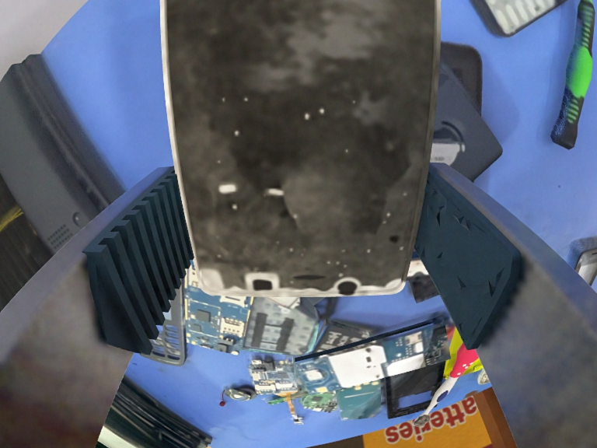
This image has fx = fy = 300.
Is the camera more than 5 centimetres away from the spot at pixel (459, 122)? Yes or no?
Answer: Yes.
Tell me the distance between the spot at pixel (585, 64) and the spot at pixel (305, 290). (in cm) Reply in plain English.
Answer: The Euclidean distance from the spot at pixel (585, 64) to the spot at pixel (305, 290) measures 17.9 centimetres.
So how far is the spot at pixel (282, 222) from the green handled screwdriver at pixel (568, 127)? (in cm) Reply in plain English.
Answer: A straight line from the spot at pixel (282, 222) to the green handled screwdriver at pixel (568, 127) would be 15.8 centimetres long.
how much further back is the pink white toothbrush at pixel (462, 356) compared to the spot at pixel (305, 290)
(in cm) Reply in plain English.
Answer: Taking the spot at pixel (305, 290) as the reference, the pink white toothbrush at pixel (462, 356) is farther away by 9.3 centimetres.
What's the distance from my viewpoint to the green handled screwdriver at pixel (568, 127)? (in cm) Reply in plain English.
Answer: The depth at the green handled screwdriver at pixel (568, 127) is 10.5 centimetres.
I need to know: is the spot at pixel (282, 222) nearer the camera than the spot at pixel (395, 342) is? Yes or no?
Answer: Yes.
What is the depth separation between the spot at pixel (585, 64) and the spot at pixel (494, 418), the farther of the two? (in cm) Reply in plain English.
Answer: Behind the spot at pixel (585, 64), at a greater camera distance, sits the spot at pixel (494, 418), by 24.7 centimetres.
